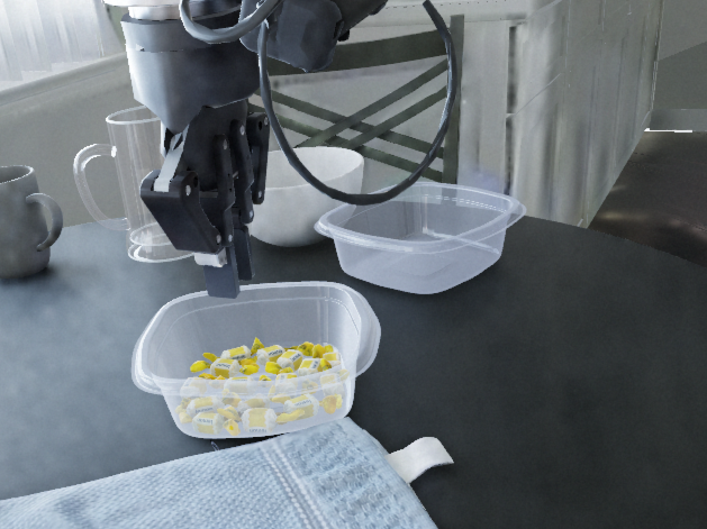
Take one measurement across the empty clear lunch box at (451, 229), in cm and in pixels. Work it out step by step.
Real size ≈ 18.3 cm
Endpoints: (339, 263), (525, 208)
Size in pixels = √((525 − 339)² + (263 − 208)²) = 194 px
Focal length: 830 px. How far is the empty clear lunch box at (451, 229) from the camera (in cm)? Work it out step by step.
Distance = focal length × real size / size in pixels = 830 × 18.3 / 194 = 78.3 cm
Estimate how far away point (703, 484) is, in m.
0.486
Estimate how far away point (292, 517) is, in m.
0.491
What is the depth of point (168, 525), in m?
0.497
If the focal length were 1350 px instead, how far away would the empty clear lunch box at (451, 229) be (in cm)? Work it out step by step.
Distance = focal length × real size / size in pixels = 1350 × 18.3 / 194 = 127.3 cm
